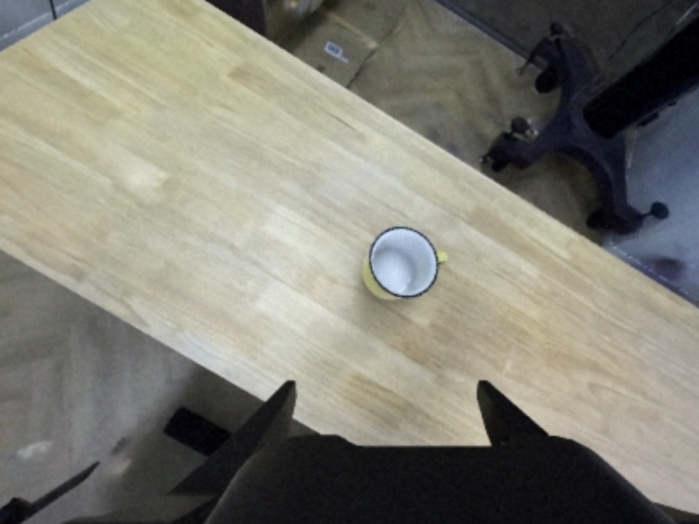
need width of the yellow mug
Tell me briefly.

About 9.5 centimetres.

